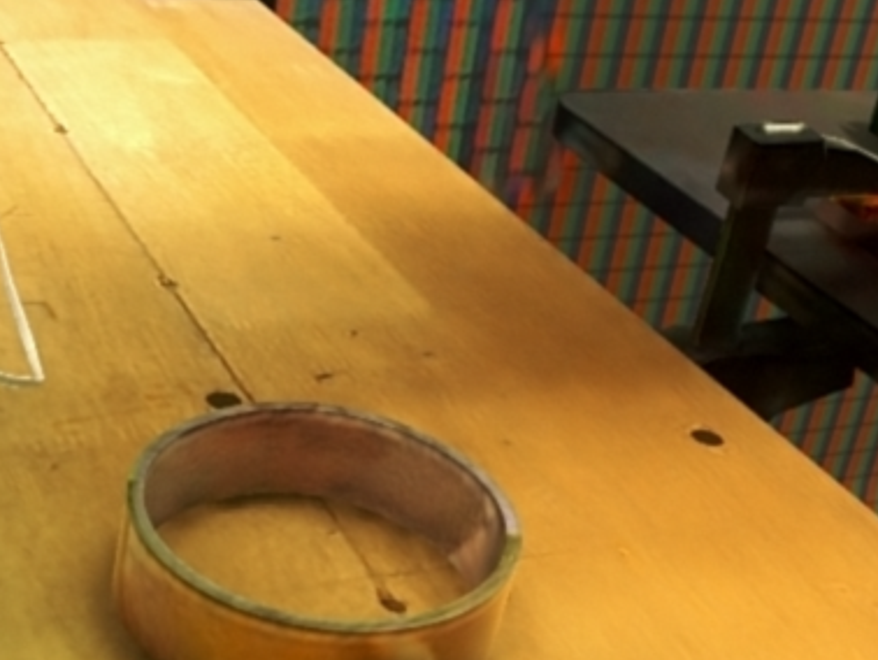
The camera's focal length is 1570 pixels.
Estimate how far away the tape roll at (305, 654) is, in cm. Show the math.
True size ≈ 7.7 cm
Edges: (123, 510), (499, 620)
Size in pixels = sqrt((499 - 123)^2 + (620 - 510)^2) = 392 px
Distance = focal length * true size / size in pixels = 1570 * 7.7 / 392 = 30.8 cm
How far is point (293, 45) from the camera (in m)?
0.706
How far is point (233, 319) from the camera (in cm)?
45.1
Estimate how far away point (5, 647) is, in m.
0.308
